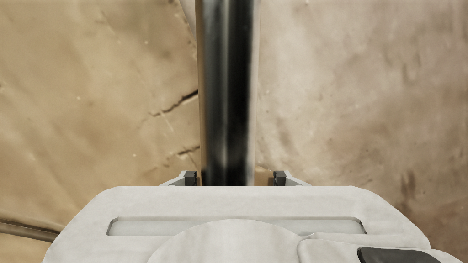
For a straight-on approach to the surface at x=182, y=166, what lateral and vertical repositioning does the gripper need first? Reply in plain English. That's 6.0 cm left and 0.1 cm up.
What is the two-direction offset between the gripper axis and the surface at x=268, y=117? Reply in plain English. About 3.8 cm right and 5.6 cm up.
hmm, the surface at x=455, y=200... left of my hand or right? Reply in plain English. Right.
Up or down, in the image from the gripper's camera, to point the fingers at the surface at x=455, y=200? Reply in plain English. Down from the camera's view.
